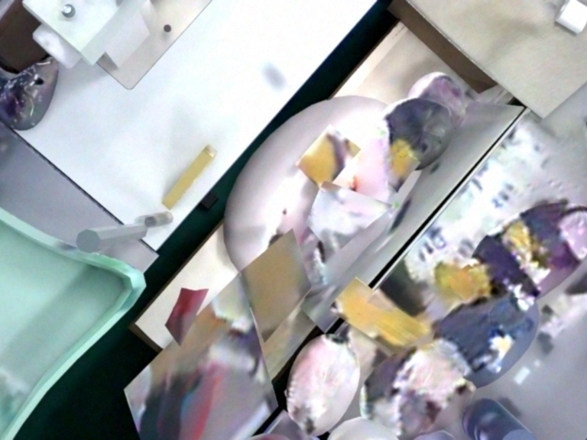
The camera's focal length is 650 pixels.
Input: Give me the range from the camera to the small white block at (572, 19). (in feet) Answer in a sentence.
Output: Relative to the camera, the small white block at (572, 19) sits at a depth of 4.2 feet.
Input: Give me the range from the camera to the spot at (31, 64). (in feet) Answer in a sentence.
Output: Relative to the camera, the spot at (31, 64) sits at a depth of 3.9 feet.
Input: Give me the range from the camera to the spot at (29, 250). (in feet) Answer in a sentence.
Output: Relative to the camera, the spot at (29, 250) sits at a depth of 4.0 feet.
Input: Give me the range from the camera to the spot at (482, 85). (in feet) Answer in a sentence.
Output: Relative to the camera, the spot at (482, 85) sits at a depth of 4.8 feet.
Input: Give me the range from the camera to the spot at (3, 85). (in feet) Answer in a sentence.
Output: Relative to the camera, the spot at (3, 85) sits at a depth of 3.9 feet.
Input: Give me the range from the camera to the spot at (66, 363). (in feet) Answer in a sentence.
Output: Relative to the camera, the spot at (66, 363) sits at a depth of 3.7 feet.
